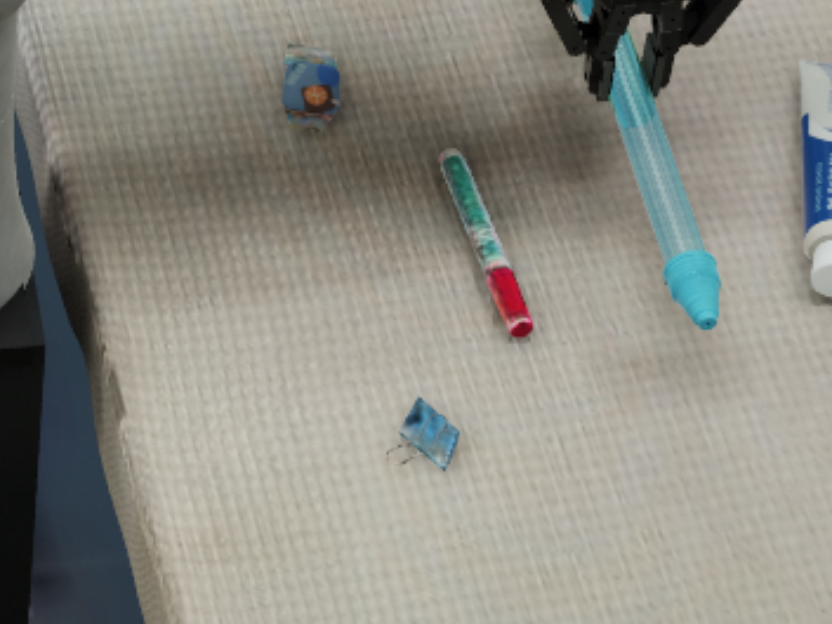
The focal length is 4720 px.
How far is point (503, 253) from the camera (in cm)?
281.4
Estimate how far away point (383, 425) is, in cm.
273.2
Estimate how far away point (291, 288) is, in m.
2.796
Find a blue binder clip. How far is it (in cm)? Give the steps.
Location: (416, 427)
Edges: (401, 427), (452, 456)
Span in pixels = √((452 − 401)² + (456 − 427)²) = 59 px
Physical span ≈ 3.6 cm
Depth = focal length × physical span / span in pixels = 4720 × 3.6 / 59 = 288.0 cm
